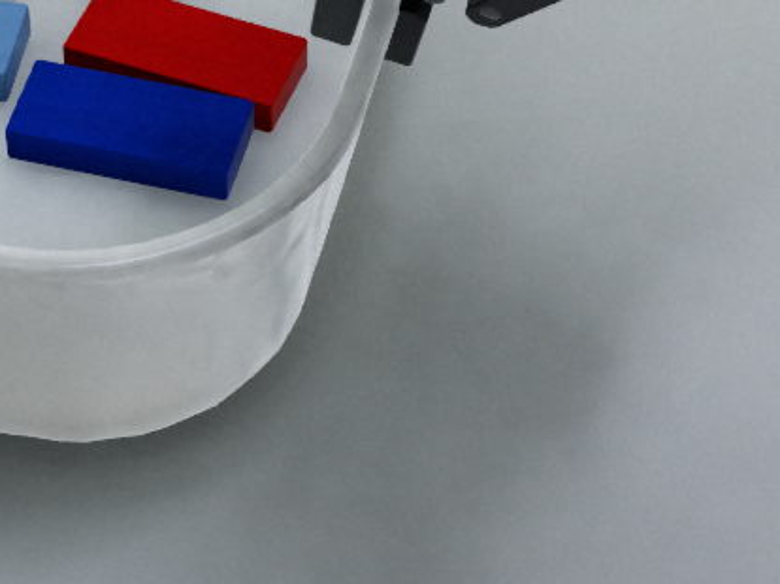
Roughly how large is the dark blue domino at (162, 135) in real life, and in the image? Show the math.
Physical span ~ 4.3 cm
Edge pixels: (15, 106), (244, 152)
Span in pixels = sqrt((244 - 15)**2 + (152 - 106)**2) = 234 px
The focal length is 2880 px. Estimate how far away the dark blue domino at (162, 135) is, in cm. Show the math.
Distance = focal length * physical span / span in pixels = 2880 * 4.3 / 234 = 52.9 cm
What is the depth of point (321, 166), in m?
0.456
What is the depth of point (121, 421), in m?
0.488
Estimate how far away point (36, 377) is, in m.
0.475
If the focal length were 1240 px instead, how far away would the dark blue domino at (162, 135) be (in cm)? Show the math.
Distance = focal length * physical span / span in pixels = 1240 * 4.3 / 234 = 22.8 cm
